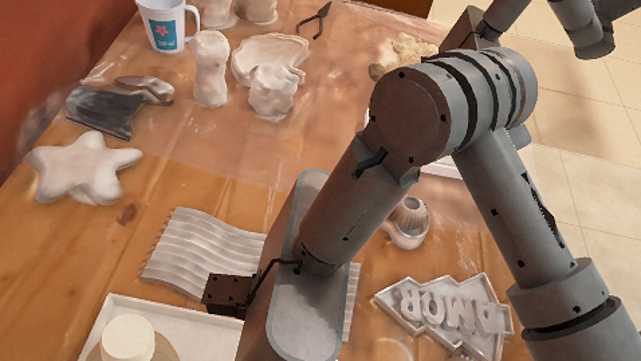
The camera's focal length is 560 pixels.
Would you say the white plastic mug at 161,7 sits under 500 mm away from the camera? Return a boolean.
false

Quick one: depth of the beige jar at 255,7 (mm)?
The depth is 1078 mm.

What's the camera's distance to point 518,247 (mm)?
It's 289 mm away.

Next, the distance between the white plastic mug at 161,7 and the white starfish ornament at 67,163. Give it in mm.
383 mm

Where along the depth axis is the white tree-shaped tray at 453,340, counting from the camera (mm)?
Maybe 678 mm.

what's the real distance the white tree-shaped tray at 453,340 to the beige jar at 255,7
Give it in mm.
724 mm or so.

Compare the depth of the white starfish ornament at 67,163 and point 482,62; which is closer to the camera?
Point 482,62 sits closer.

